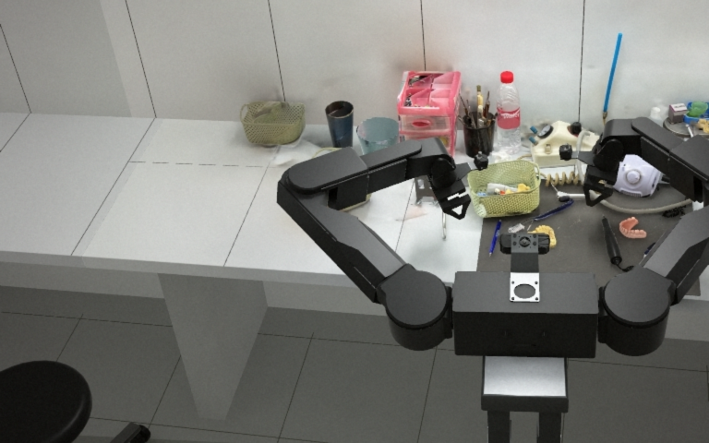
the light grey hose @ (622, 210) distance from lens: 8 ft
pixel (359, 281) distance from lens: 7 ft
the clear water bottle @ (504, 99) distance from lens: 9 ft
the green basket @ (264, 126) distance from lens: 9 ft
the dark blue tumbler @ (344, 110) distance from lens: 9 ft
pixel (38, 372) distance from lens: 9 ft
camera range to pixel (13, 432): 8 ft
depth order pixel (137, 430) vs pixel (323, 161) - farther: pixel (137, 430)
